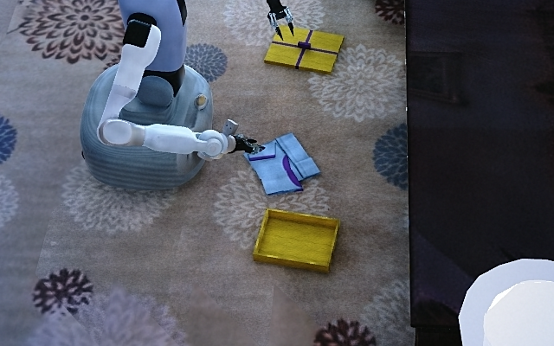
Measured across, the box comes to 0.29 meters.
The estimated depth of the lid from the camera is 4.90 meters.
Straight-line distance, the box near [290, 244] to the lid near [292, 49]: 1.06 meters.
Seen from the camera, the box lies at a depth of 4.22 meters.
